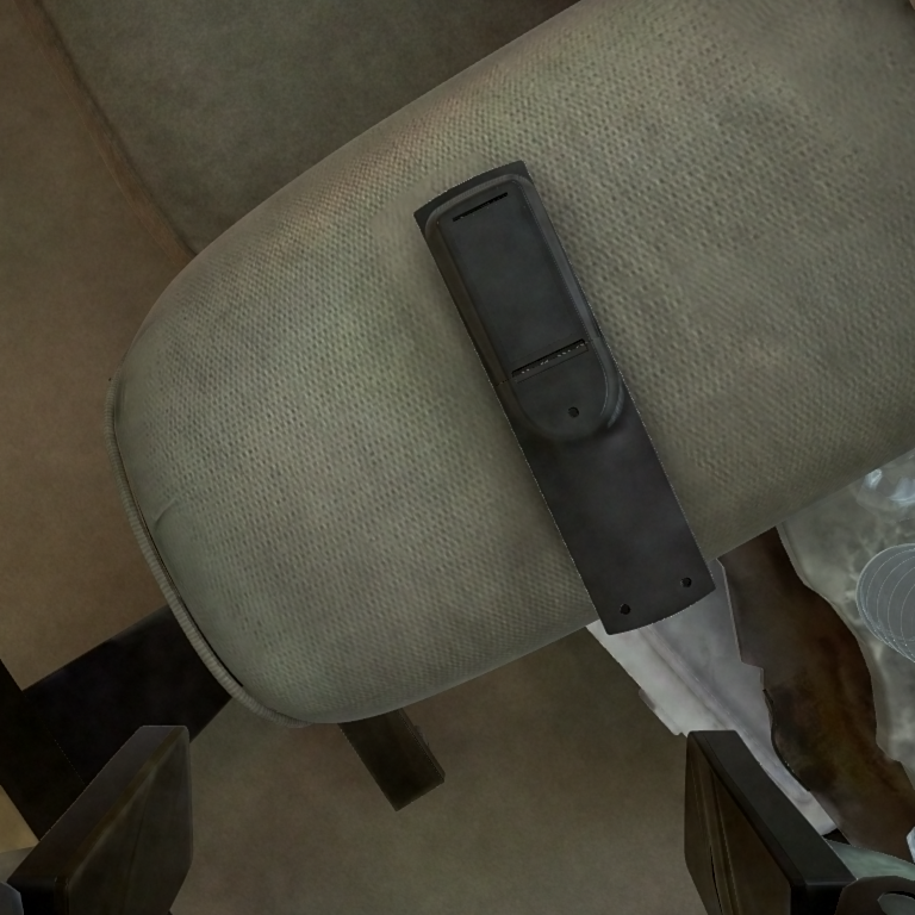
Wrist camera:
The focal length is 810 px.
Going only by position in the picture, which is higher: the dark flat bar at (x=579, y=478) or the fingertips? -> the dark flat bar at (x=579, y=478)
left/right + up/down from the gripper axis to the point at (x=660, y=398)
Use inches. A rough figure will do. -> right by 3 in, up by 2 in
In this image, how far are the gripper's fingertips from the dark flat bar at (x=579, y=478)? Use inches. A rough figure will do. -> 8 in
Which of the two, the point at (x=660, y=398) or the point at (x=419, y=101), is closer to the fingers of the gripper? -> the point at (x=660, y=398)
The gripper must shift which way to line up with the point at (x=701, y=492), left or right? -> right
